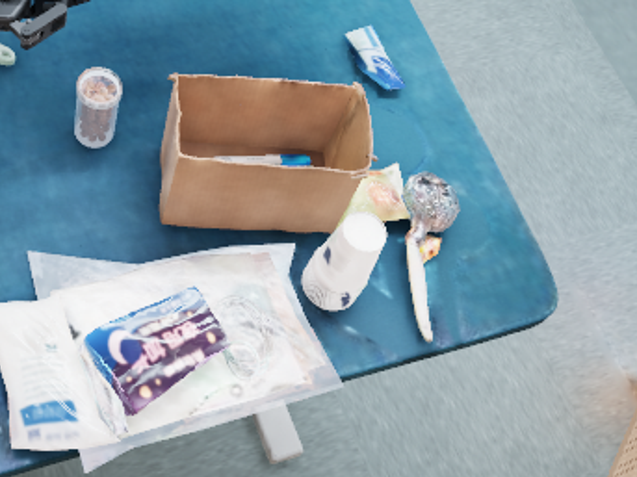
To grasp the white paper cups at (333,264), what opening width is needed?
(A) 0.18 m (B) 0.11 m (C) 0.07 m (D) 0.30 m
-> C
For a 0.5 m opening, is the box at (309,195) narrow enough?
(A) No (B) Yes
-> B
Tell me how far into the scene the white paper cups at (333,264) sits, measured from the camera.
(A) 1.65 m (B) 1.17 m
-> B
